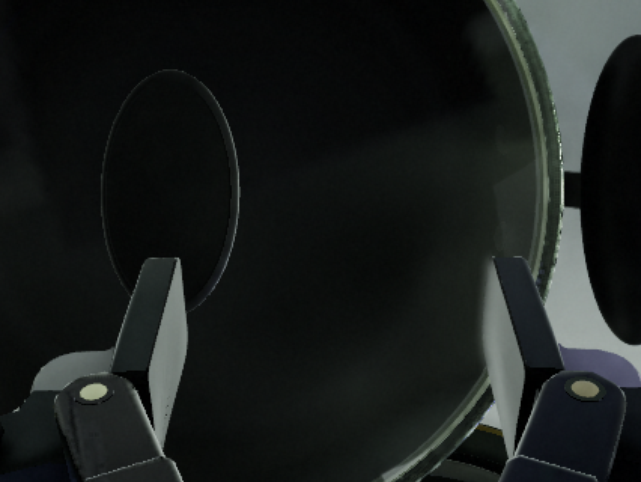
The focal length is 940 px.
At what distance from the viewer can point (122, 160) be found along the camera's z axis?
23.9 centimetres

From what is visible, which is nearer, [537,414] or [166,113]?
[537,414]

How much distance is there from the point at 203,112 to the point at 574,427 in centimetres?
13.9

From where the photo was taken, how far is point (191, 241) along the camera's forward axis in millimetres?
241

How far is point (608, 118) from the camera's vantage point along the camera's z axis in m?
0.301

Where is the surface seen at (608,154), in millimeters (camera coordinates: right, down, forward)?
(92, -28, 301)

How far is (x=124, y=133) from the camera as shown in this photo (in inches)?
9.43

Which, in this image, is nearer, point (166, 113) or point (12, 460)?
point (12, 460)

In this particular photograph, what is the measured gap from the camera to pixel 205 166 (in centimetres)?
24.0

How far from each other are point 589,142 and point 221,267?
135 millimetres

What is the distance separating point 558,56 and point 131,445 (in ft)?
1.089

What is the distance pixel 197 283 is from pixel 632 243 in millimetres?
143

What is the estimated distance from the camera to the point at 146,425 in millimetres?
134

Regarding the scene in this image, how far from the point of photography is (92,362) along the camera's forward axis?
154 millimetres

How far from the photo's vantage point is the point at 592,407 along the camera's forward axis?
0.443 ft

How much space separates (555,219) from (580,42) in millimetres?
153

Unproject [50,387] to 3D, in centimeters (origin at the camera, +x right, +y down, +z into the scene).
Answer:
(-4.2, 2.3, 14.9)

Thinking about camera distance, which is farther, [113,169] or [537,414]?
[113,169]

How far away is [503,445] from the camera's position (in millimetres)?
422

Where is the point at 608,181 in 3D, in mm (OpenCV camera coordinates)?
(92, -19, 301)

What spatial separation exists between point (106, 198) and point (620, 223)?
0.530ft
